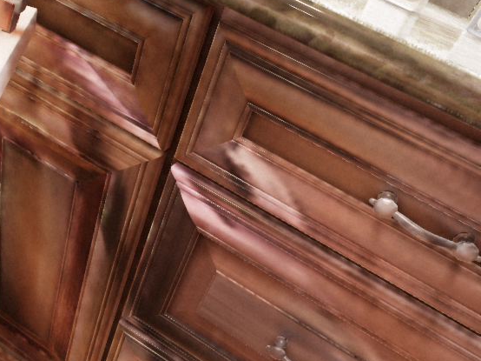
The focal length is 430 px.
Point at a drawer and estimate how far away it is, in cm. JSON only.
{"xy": [405, 167], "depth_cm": 37.1}
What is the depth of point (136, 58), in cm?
44.5
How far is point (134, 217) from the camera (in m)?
0.54
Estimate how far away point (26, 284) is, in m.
0.73
